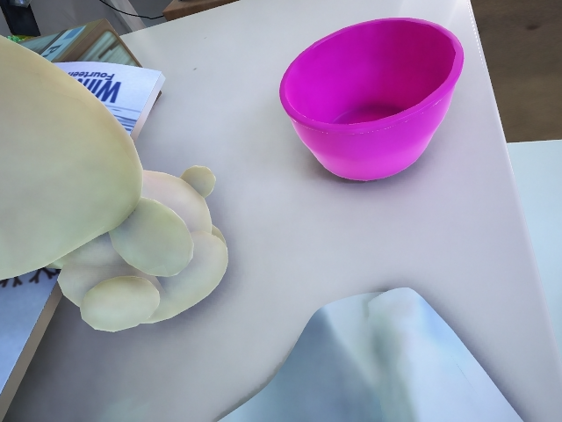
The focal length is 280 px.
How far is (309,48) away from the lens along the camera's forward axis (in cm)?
11.0

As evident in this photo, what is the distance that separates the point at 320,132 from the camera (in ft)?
0.287

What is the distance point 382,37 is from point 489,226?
0.259ft

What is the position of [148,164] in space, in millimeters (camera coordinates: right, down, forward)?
(-76, -27, 165)

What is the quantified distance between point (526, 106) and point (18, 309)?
1812mm

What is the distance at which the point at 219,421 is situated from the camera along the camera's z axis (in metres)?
0.082

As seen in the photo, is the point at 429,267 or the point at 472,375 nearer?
the point at 472,375

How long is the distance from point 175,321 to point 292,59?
0.522ft

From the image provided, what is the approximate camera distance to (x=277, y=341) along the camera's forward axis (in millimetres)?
91

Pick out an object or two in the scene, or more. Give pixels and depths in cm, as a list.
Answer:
- pink container [396, 98]: 12.2 cm
- cream figurine [126, 251]: 6.6 cm

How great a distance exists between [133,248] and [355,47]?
110 mm

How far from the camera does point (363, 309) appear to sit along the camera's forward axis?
0.281 feet

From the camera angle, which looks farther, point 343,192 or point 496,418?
point 343,192

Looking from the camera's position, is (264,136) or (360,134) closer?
(360,134)

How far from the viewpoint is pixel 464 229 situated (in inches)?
3.57

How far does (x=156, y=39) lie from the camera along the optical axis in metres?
0.272

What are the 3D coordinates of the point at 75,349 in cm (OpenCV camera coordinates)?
(-8.1, 5.5, 11.4)

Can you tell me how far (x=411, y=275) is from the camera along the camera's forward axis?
88mm
